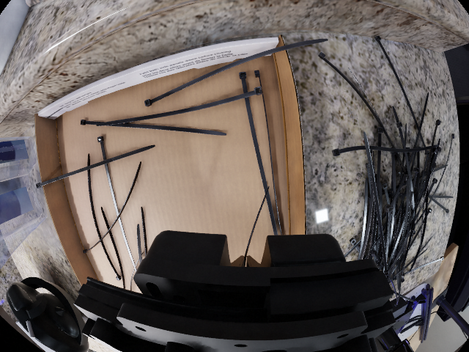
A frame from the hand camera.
Q1. So how far away from us is the zip tie at (259, 92) in this picture?
A1. The zip tie at (259, 92) sits about 17.0 cm away.

Q2. How far must the end effector travel sideways and vertically to aim directly at the zip tie at (259, 92)?
A2. Go 0.9 cm right and 12.3 cm up.

